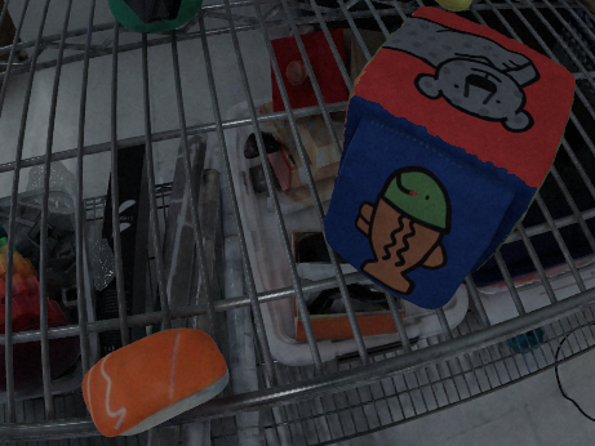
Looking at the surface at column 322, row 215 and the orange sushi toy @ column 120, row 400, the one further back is the surface at column 322, row 215.
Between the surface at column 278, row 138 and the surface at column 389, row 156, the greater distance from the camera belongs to the surface at column 278, row 138.
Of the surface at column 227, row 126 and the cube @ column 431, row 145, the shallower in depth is the cube @ column 431, row 145.
